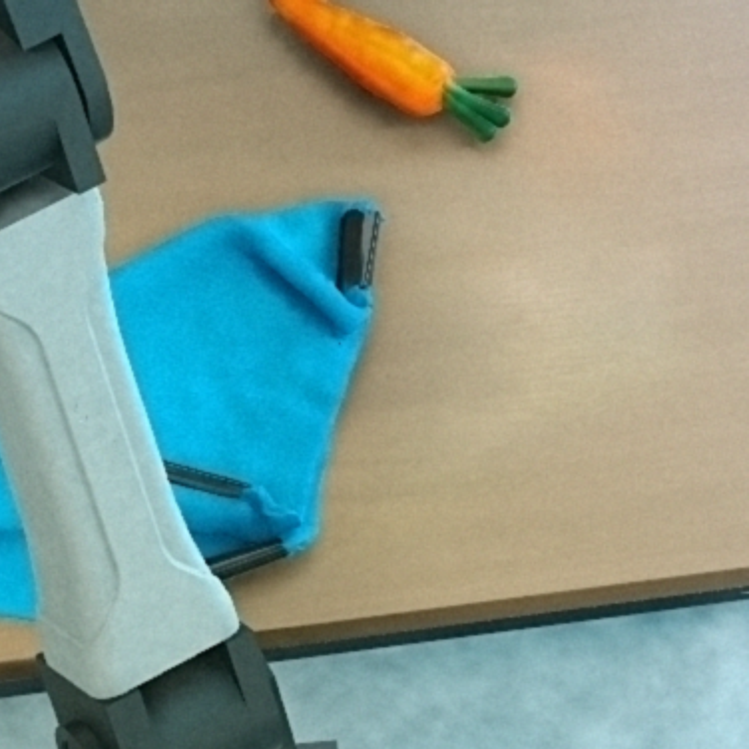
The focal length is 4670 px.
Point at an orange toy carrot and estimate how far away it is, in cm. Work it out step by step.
Pixel: (355, 40)
Edge pixels: (290, 25), (509, 116)
Size in pixels = √((509 − 290)² + (116 − 25)²) = 237 px
Physical size ≈ 11.0 cm
Depth = focal length × physical size / size in pixels = 4670 × 11.0 / 237 = 216.8 cm
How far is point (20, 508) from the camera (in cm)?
177.1
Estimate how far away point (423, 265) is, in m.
2.063
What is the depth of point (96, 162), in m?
1.689
